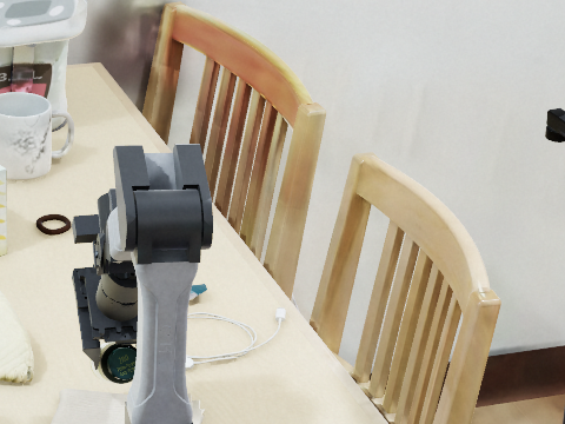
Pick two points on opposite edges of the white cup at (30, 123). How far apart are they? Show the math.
Real span ~ 13.1 cm
Edge pixels: (30, 93), (30, 180)
Apparent span = 180 - 93 = 87 px
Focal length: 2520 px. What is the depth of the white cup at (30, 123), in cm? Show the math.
Distance from the camera = focal length * real span / apparent span = 2520 * 13.1 / 87 = 379.4 cm
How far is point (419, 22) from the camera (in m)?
4.297
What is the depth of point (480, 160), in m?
4.487
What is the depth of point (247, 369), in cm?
323.7
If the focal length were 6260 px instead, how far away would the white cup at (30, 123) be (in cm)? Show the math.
Distance from the camera = focal length * real span / apparent span = 6260 * 13.1 / 87 = 942.6 cm
